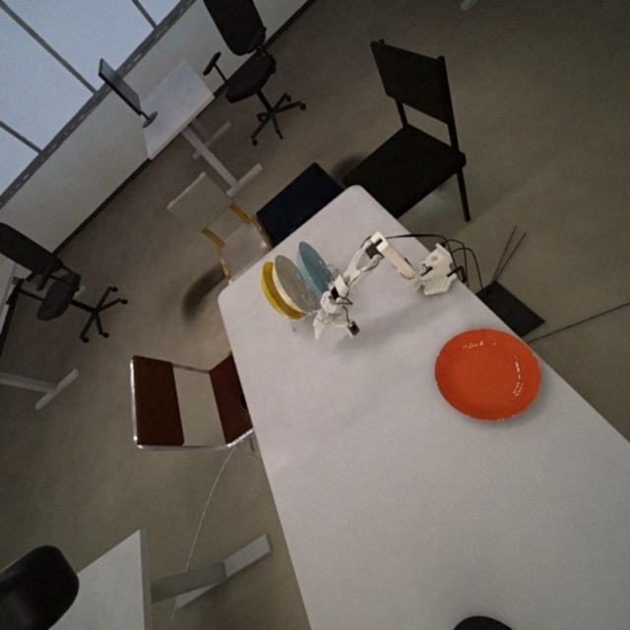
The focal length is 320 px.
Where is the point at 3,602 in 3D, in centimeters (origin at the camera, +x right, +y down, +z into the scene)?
(-11.8, 10.9, 12.0)

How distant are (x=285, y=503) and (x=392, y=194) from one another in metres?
1.288

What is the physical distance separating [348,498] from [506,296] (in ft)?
3.838

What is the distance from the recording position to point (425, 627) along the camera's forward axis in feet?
1.890

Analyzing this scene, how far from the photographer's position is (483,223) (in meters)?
1.646

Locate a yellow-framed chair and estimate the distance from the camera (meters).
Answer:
[199, 205], 1.699 meters

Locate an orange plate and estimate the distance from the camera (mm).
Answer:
(485,370), 701 mm

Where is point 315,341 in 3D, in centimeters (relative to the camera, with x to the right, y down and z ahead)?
(0.2, 8.0, 96.5)

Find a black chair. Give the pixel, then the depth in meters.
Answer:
(389, 167), 1.529 meters

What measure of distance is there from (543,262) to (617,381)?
0.559m

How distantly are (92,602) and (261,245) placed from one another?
154.7cm

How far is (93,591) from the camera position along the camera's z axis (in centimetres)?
98.0

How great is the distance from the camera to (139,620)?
86.1 cm

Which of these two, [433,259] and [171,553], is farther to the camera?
[171,553]

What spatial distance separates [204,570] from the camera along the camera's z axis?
4.663 ft

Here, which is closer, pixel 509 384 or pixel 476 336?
pixel 509 384

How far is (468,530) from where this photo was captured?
60.4 centimetres

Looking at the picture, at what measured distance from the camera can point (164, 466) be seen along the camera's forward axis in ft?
6.646

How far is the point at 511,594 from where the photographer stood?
1.775ft

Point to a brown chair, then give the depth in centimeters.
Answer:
[165,434], 113.8 centimeters

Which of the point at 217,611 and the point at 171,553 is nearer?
the point at 217,611
